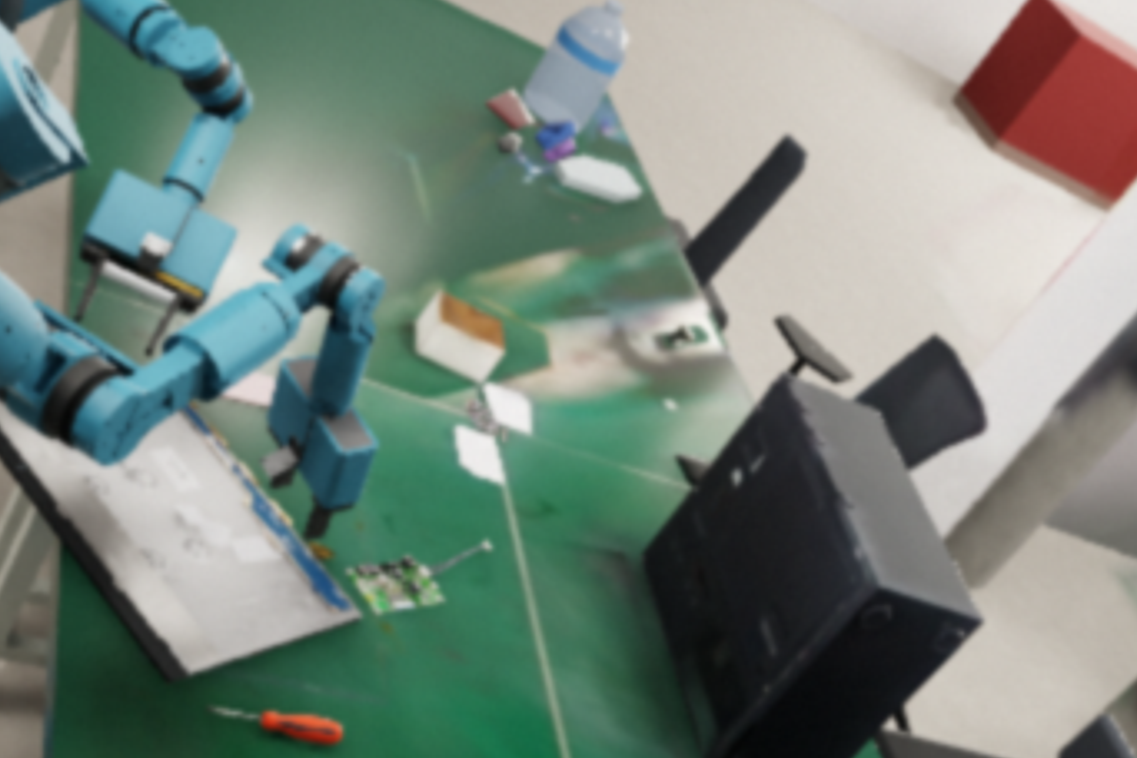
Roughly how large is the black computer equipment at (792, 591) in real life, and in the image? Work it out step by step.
Real span: about 41.7 cm
Edge pixels: (684, 705), (907, 472)
Span in pixels = sqrt((907 - 684)^2 + (705 - 472)^2) = 323 px
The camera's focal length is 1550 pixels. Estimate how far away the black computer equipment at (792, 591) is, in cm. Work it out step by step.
Distance from the camera = focal length * real span / span in pixels = 1550 * 41.7 / 323 = 200.1 cm
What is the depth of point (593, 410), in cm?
248.2
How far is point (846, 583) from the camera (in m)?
1.813
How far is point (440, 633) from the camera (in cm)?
187.3
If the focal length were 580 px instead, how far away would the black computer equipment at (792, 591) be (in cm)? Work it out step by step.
Distance from the camera = focal length * real span / span in pixels = 580 * 41.7 / 323 = 74.9 cm
